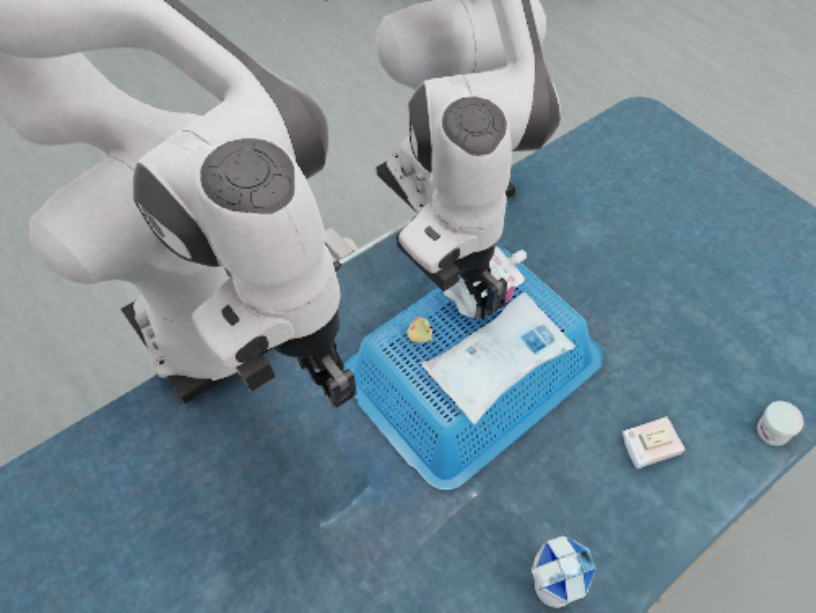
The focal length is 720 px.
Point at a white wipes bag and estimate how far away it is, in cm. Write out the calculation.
Pixel: (517, 342)
Edge pixels: (479, 330), (518, 381)
Size in pixels = sqrt((518 - 479)**2 + (381 - 330)**2) = 64 px
Actual size ~ 9.4 cm
Distance = focal length * actual size / size in pixels = 720 * 9.4 / 64 = 105.8 cm
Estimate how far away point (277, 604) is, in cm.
91.8
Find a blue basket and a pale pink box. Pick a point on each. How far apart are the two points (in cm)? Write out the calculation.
Blue basket: pixel (444, 464), depth ~ 99.4 cm
Pale pink box: pixel (639, 457), depth ~ 102.8 cm
Gap in the image plane ~ 27.8 cm
Depth gap = 102.8 - 99.4 = 3.4 cm
Total distance = sqrt(gap in the image plane**2 + depth gap**2) = sqrt(27.8**2 + 3.4**2) = 28.0 cm
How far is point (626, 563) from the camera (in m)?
0.963
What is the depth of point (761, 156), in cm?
249.6
